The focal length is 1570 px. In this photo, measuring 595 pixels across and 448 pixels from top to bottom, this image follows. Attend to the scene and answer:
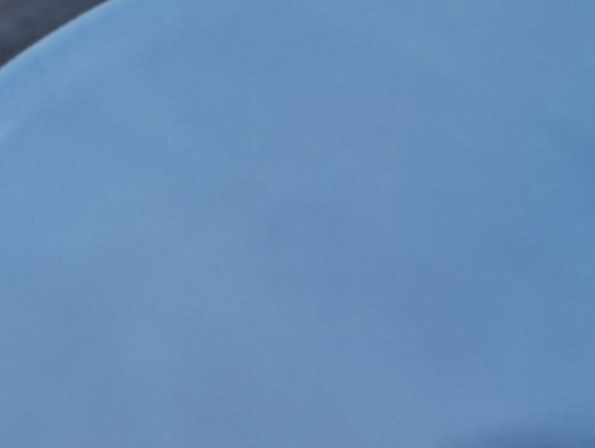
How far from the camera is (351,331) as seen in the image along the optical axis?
0.092 metres

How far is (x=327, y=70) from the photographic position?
0.098 meters

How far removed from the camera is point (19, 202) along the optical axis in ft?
0.307

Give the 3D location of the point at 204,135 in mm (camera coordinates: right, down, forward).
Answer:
(-6, -5, 96)

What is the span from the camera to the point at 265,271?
0.304ft

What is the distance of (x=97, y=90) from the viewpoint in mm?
97

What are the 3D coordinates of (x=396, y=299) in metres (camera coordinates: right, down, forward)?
(0.006, 0.004, 0.093)

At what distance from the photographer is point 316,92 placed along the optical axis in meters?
0.097

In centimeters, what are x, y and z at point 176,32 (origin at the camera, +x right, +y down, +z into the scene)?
(-0.8, -1.2, 9.8)

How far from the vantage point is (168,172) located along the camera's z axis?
0.095 m

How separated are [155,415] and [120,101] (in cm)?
2.0

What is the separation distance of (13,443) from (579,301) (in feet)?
0.112

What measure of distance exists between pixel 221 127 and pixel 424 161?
0.013 meters

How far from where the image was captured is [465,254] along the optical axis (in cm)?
9.4

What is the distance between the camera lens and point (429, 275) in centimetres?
9.3
